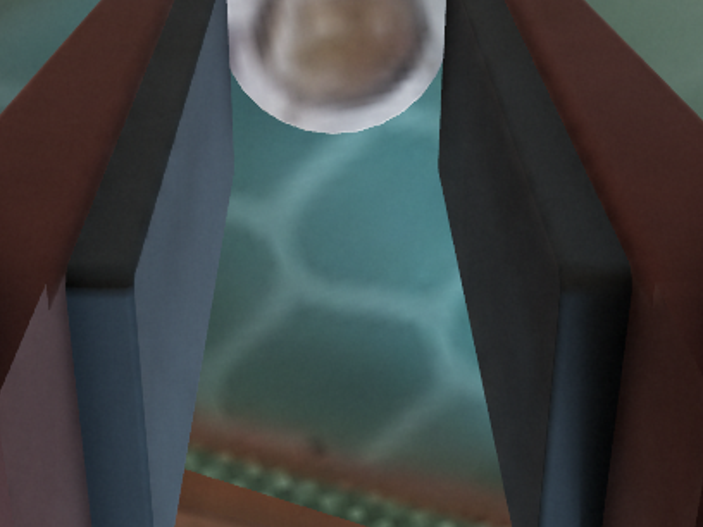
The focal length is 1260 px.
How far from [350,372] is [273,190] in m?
0.025

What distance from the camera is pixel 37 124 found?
0.069 m

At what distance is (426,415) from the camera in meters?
0.154

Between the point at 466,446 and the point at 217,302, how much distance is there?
3.6 centimetres

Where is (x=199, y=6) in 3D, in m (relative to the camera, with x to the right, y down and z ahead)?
(-0.011, -0.019, 0.094)

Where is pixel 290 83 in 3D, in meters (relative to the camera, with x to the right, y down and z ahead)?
(-0.005, -0.016, 0.112)

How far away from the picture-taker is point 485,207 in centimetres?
8.2

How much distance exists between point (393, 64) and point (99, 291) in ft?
0.201

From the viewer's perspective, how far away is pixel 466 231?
9.3 cm

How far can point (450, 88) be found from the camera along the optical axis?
104 millimetres

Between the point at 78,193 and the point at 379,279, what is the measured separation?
0.294ft

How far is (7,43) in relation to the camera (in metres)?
0.139

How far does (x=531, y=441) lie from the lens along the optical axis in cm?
6.3

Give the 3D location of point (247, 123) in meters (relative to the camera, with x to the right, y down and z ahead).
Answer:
(-0.012, -0.016, 0.142)

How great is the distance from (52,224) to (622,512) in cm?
2.9

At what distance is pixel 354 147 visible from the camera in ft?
0.469

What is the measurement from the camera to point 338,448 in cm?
15.6

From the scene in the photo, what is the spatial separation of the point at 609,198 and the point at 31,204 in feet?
0.090
